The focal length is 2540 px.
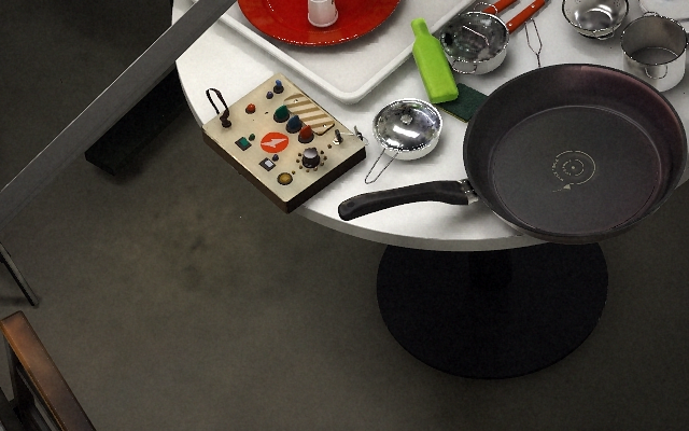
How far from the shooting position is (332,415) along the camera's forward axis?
4.249 metres

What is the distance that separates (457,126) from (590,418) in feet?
2.456

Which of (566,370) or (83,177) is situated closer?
(566,370)

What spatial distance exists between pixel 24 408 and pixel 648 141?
1024mm

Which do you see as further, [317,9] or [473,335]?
[473,335]

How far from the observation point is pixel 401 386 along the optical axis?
4.273 meters

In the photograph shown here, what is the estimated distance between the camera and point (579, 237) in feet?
11.344

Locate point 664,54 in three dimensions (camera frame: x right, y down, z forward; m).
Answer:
(0.468, -0.235, 3.716)

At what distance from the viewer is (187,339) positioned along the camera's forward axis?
4370 millimetres

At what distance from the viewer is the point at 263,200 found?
14.907 feet

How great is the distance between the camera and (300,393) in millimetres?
4282

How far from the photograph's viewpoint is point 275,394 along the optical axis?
4285 mm

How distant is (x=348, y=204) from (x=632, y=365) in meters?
0.949

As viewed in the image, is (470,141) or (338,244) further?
(338,244)

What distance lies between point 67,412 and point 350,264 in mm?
968

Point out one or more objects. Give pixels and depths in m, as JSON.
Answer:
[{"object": "metal container", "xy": [649, 47], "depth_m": 3.726}, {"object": "dark frying pan", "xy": [523, 142], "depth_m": 3.631}, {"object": "small shaker bottle", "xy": [325, 16], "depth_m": 3.783}, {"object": "metal cookware", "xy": [416, 129], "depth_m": 3.626}, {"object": "wooden toy board", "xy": [291, 144], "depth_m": 3.635}]

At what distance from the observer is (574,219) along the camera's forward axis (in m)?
3.538

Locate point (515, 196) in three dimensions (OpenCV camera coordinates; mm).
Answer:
(240, -26, 3572)
